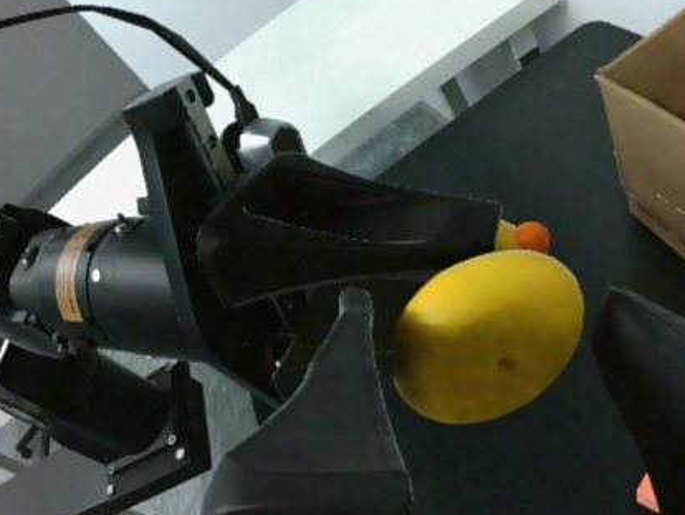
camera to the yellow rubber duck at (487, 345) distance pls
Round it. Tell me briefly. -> Along the camera's viewing axis, the yellow rubber duck at (487, 345) is 11cm out.
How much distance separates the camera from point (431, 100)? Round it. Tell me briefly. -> Seen from the camera, point (431, 100) lies at a depth of 177cm.
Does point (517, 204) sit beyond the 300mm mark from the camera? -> Yes
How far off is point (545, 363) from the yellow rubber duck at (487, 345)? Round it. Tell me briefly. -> The Euclidean distance from the yellow rubber duck at (487, 345) to point (545, 363) measures 2cm.
